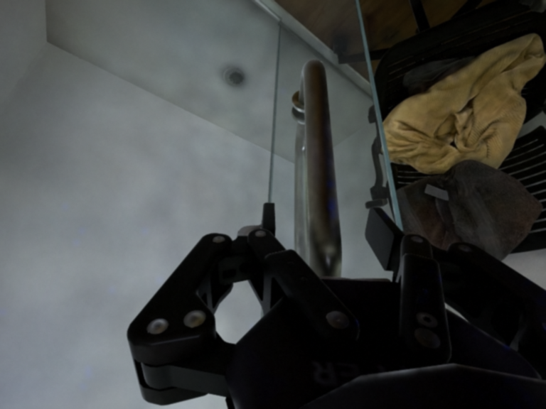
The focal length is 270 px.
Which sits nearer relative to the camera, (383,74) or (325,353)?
(325,353)

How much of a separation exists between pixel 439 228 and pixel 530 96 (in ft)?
1.490

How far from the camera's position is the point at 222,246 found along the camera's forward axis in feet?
0.369

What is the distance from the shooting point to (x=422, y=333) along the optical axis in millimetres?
70

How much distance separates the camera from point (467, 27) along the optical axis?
24.58 inches

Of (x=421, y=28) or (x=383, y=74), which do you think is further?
(x=421, y=28)

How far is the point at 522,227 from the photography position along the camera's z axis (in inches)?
28.80

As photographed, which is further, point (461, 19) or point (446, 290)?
point (461, 19)

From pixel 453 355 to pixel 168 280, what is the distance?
87 millimetres

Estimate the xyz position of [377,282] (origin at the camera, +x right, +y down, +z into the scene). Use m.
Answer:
(0.038, 0.029, 0.099)

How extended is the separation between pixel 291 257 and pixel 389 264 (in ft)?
0.219

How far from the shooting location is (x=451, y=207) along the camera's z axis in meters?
0.800

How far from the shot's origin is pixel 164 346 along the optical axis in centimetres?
7.1

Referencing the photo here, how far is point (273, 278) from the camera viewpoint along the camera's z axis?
100mm

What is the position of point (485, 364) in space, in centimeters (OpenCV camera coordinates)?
(5.5, 4.2, 7.0)

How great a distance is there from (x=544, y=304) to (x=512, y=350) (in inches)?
1.00

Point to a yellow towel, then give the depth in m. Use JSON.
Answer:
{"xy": [462, 103], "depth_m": 0.762}

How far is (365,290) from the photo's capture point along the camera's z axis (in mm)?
94
